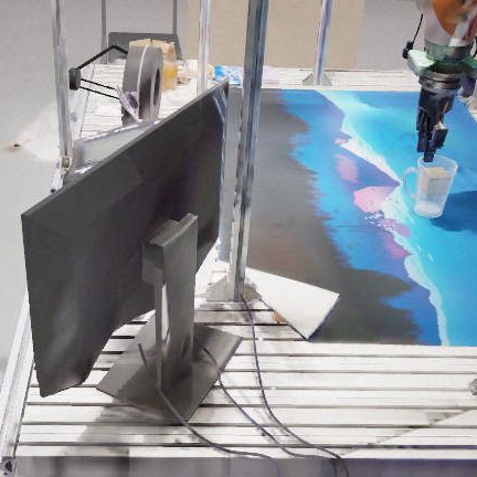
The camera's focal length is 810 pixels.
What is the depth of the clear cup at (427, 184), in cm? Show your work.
Real size ≈ 11.2 cm
Endpoints: (403, 176), (449, 191)
Size in the image = √((449 − 403)² + (191 − 176)²) = 48 px
Distance = focal length × real size ÷ size in the image = 810 × 11.2 ÷ 48 = 189.0 cm
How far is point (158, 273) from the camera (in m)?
1.262
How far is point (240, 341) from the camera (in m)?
1.513
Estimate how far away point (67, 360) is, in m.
1.183
